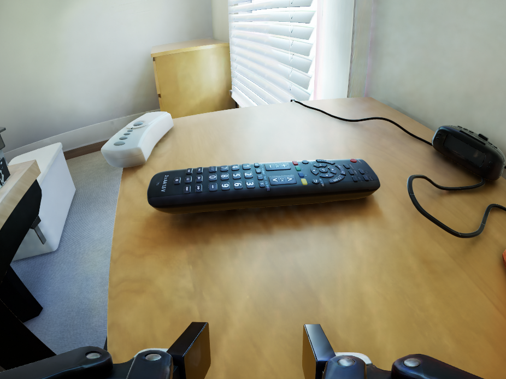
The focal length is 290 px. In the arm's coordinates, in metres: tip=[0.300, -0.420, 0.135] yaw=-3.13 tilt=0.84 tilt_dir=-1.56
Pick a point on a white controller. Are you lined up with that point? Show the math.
White controller: pixel (144, 132)
Where the gripper would land if lowered straight down: (259, 373)
Offset right in the image ≈ -0.153 m
Offset up in the image ≈ 0.266 m
Image right, in the arm's axes = (cos(yaw), sin(yaw)) = (cos(-3.13), sin(-3.13)) = (-1.000, -0.012)
Image up, in the arm's axes = (-sin(yaw), cos(yaw)) = (0.012, -1.000)
Move = offset right × image right + offset up × image up = -0.153 × (-1.000, -0.012) + 0.266 × (0.012, -1.000) = (0.156, -0.264) m
Goal = tip + move = (0.300, -0.420) + (0.156, -0.264) = (0.456, -0.684) m
Length of the move = √(0.156² + (-0.264)²) = 0.307 m
Lined up (within 0.02 m)? 0.307 ≥ 0.02, so no
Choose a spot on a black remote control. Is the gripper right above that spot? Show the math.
Black remote control: pixel (185, 196)
Where the gripper would land if lowered straight down: (259, 373)
Offset right in the image ≈ -0.063 m
Offset up in the image ≈ 0.131 m
Image right, in the arm's axes = (cos(yaw), sin(yaw)) = (cos(-3.13), sin(-3.13)) = (-1.000, -0.012)
Image up, in the arm's axes = (-sin(yaw), cos(yaw)) = (0.012, -1.000)
Move = offset right × image right + offset up × image up = -0.063 × (-1.000, -0.012) + 0.131 × (0.012, -1.000) = (0.065, -0.130) m
Goal = tip + move = (0.300, -0.420) + (0.065, -0.130) = (0.365, -0.550) m
Length of the move = √(0.065² + (-0.130)²) = 0.145 m
Lined up (within 0.02 m)? 0.145 ≥ 0.02, so no
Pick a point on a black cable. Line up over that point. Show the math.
Black cable: pixel (413, 136)
Where the gripper would land if lowered straight down: (259, 373)
Offset right in the image ≈ 0.224 m
Offset up in the image ≈ 0.317 m
Image right, in the arm's axes = (cos(yaw), sin(yaw)) = (cos(-3.13), sin(-3.13)) = (-1.000, -0.012)
Image up, in the arm's axes = (-sin(yaw), cos(yaw)) = (0.012, -1.000)
Move = offset right × image right + offset up × image up = 0.224 × (-1.000, -0.012) + 0.317 × (0.012, -1.000) = (-0.220, -0.320) m
Goal = tip + move = (0.300, -0.420) + (-0.220, -0.320) = (0.080, -0.740) m
Length of the move = √((-0.220)² + (-0.320)²) = 0.388 m
Lined up before the move (within 0.02 m)? 0.388 ≥ 0.02, so no
